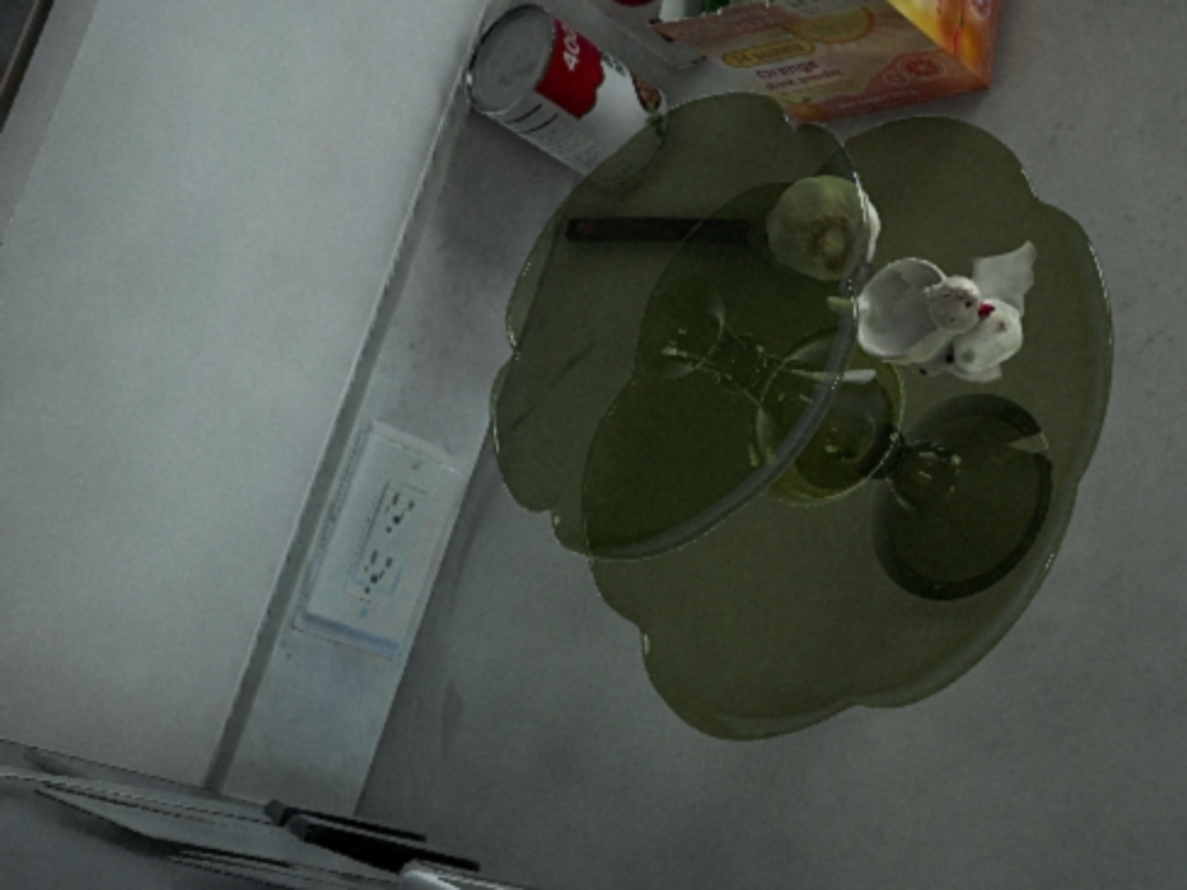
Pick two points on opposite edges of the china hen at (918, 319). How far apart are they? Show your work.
True span: about 4.5 cm
Endpoints: (897, 361), (942, 272)
Apparent span = sqrt((942 - 897)^2 + (361 - 272)^2) = 100 px
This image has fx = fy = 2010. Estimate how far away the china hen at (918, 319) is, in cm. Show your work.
Distance from the camera = focal length * true span / apparent span = 2010 * 4.5 / 100 = 90.5 cm
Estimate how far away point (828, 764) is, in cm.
104.0
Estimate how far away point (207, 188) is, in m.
1.15
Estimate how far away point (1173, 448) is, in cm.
97.8
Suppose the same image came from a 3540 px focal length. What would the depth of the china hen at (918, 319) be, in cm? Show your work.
Distance from the camera = focal length * true span / apparent span = 3540 * 4.5 / 100 = 159.3 cm
